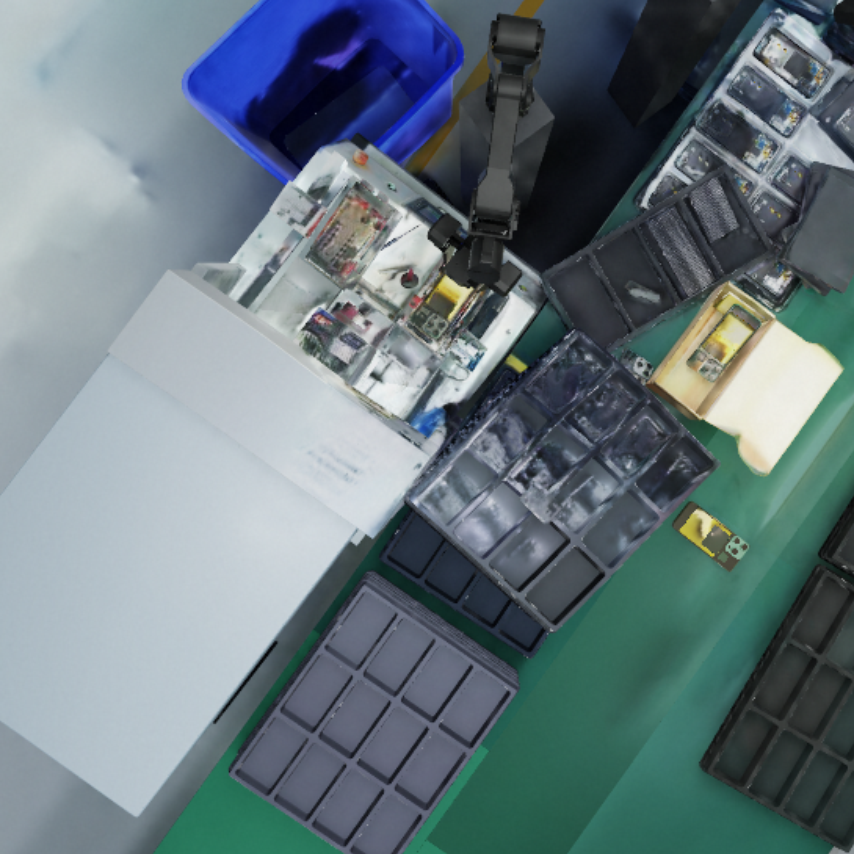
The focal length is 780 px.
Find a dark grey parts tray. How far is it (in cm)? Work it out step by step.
Pixel: (594, 309)
Endpoints: (562, 321), (751, 208)
Apparent span = sqrt((751 - 562)^2 + (321 - 208)^2) = 220 px
True span ≈ 44.7 cm
Depth = focal length * true span / apparent span = 780 * 44.7 / 220 = 158.5 cm
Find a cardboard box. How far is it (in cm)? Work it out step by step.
Pixel: (782, 398)
Endpoints: (683, 332), (805, 421)
Apparent span = sqrt((805 - 683)^2 + (421 - 332)^2) = 151 px
True span ≈ 30.5 cm
Depth = focal length * true span / apparent span = 780 * 30.5 / 151 = 157.5 cm
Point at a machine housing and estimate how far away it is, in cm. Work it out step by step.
Pixel: (69, 561)
Endpoints: (23, 736), (433, 191)
Apparent span = sqrt((433 - 23)^2 + (736 - 191)^2) = 682 px
True span ≈ 129.9 cm
Depth = focal length * true span / apparent span = 780 * 129.9 / 682 = 148.6 cm
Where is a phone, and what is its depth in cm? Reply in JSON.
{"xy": [442, 293], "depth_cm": 155.0}
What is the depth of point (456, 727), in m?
1.532
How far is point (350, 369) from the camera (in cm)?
150.4
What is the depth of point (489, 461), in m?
1.416
